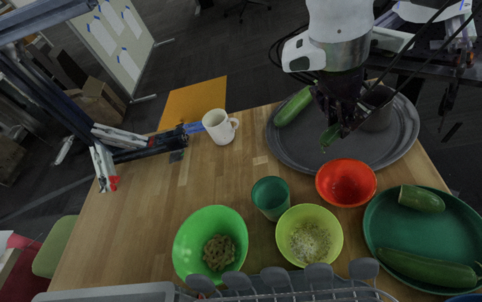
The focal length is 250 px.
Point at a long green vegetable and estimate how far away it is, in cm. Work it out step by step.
Location: (432, 271)
Opposite edges: (424, 282), (429, 258)
Size in pixels = √((429 − 424)² + (282 − 258)²) = 25 px
Real size ≈ 3.7 cm
Distance = focal length × real size / size in pixels = 250 × 3.7 / 25 = 37.0 cm
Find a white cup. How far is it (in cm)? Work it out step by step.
Location: (216, 134)
Opposite edges: (207, 112), (233, 138)
Size in pixels = √((233 − 207)² + (138 − 112)²) = 37 px
Real size ≈ 10.4 cm
Distance = focal length × real size / size in pixels = 250 × 10.4 / 37 = 70.3 cm
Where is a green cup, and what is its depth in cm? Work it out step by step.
Location: (266, 189)
Opposite edges: (259, 209), (286, 182)
Size in pixels = √((286 − 259)² + (209 − 182)²) = 38 px
Real size ≈ 7.5 cm
Distance = focal length × real size / size in pixels = 250 × 7.5 / 38 = 49.3 cm
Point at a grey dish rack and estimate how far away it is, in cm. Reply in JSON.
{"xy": [357, 271], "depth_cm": 33.5}
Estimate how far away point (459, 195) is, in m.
1.133
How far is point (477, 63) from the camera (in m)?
0.621
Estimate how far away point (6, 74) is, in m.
0.555
